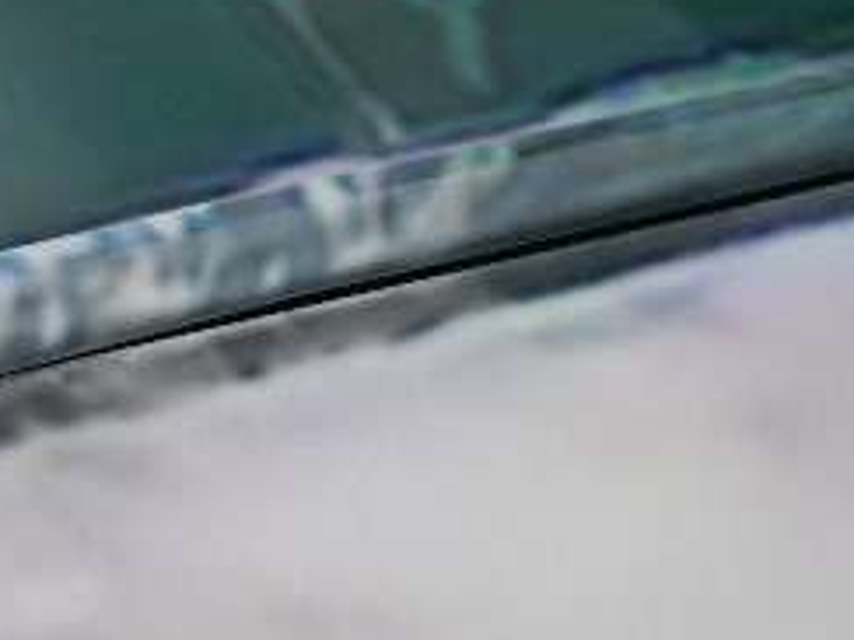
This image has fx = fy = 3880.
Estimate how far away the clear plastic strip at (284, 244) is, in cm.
45.4
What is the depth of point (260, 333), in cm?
44.5
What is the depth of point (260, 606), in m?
0.401
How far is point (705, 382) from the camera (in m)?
0.437
